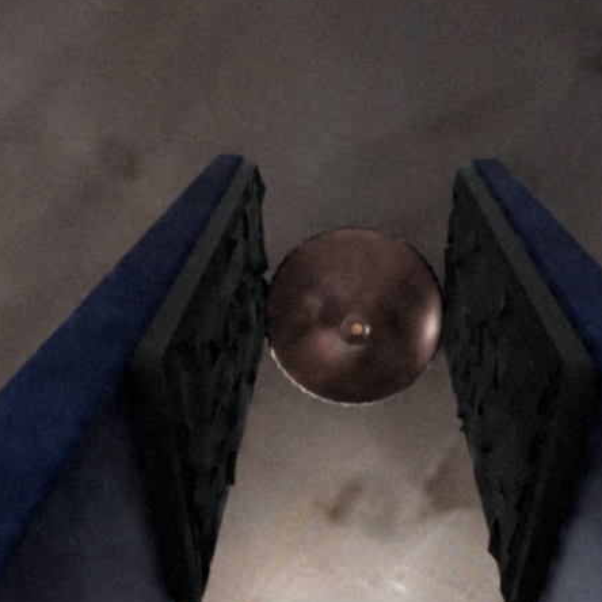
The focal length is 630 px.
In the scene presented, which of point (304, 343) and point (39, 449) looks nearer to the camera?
point (39, 449)

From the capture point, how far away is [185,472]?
0.047 m

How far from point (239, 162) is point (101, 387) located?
52mm

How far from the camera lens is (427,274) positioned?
0.087 m

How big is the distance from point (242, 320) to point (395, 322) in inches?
0.90

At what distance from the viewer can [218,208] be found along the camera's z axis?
0.070 metres

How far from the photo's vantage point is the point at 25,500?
30 millimetres

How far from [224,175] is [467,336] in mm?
35

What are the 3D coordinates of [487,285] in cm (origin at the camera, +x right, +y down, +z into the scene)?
(1.8, -0.2, 6.2)

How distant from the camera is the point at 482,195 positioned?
0.239 ft

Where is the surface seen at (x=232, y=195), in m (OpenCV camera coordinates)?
(-0.008, -0.012, 0.074)

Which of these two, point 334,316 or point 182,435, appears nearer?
point 182,435

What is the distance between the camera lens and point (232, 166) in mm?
82

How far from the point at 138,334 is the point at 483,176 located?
0.051 metres

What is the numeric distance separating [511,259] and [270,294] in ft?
0.132

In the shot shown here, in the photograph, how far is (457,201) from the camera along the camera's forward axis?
8.1 cm

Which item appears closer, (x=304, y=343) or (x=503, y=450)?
(x=503, y=450)

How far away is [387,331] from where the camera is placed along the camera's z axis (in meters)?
0.084

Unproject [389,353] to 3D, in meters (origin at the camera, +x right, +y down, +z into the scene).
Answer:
(0.012, 0.007, 0.086)

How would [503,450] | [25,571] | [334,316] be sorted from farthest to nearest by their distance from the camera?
[334,316] → [503,450] → [25,571]

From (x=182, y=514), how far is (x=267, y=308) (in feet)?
0.145

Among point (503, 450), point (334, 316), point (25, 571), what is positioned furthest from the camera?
point (334, 316)

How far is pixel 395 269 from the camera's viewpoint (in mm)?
86
